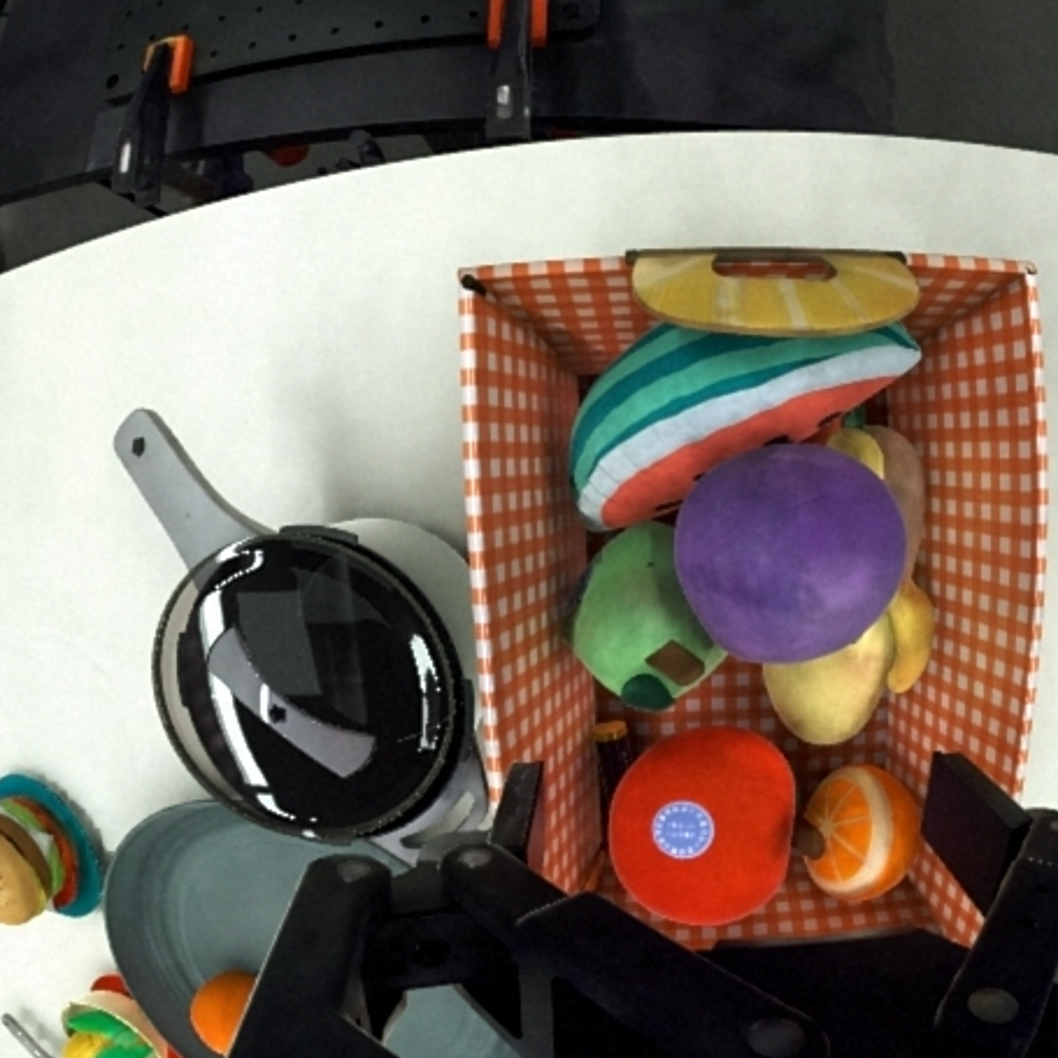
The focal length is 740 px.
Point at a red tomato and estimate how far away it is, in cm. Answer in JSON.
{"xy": [726, 854], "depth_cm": 23.2}
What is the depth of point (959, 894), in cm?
23.8
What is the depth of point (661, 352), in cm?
20.9
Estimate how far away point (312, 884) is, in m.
0.096
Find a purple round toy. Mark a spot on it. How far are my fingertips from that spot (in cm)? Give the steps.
Where the fingertips would meet: at (734, 773), depth ≈ 16.4 cm
Purple round toy: at (763, 519), depth ≈ 18.3 cm
Ahead = object depth - fingertip depth = 18.3 - 16.4 = 1.9 cm
Right of the fingertips ≈ 1.1 cm
Down from the fingertips ≈ -6.0 cm
Total distance = √(ahead² + right² + down²) = √(1.9² + 1.1² + (-6.0)²) = 6.4 cm
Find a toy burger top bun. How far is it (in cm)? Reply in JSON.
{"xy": [17, 903], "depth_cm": 29.8}
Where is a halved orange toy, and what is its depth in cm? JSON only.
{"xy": [852, 831], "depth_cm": 26.0}
